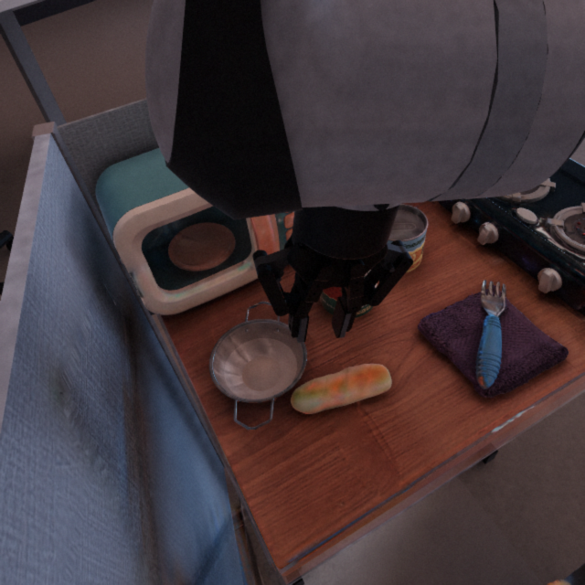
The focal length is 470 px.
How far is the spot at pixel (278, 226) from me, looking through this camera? Somewhere near 541 millimetres.
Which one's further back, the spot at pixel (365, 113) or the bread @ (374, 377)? The bread @ (374, 377) is further away.
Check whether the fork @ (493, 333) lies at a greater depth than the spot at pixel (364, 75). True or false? True.
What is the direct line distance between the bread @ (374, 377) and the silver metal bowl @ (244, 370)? Best guess: 136 millimetres.
